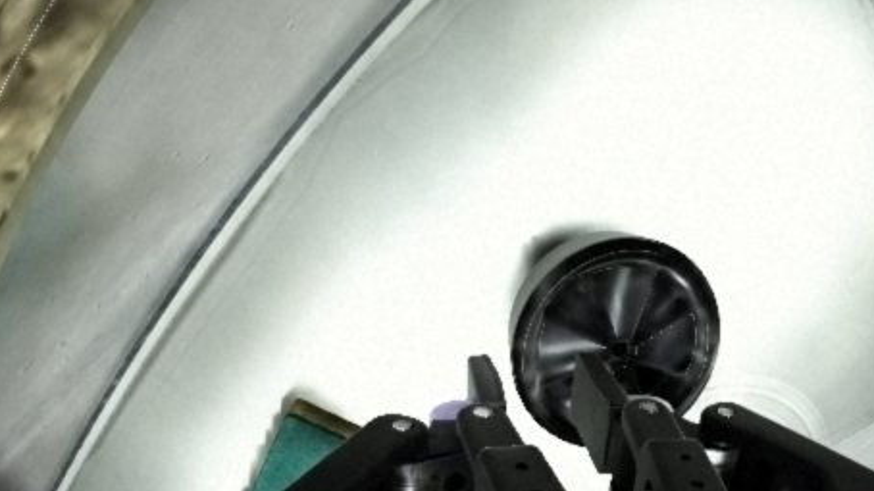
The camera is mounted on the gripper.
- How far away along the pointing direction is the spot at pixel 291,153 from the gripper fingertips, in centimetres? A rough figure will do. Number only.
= 6
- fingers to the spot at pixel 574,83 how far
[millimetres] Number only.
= 118
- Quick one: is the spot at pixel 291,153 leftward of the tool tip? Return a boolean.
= True
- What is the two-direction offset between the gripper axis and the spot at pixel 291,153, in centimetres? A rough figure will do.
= left: 8, then up: 7
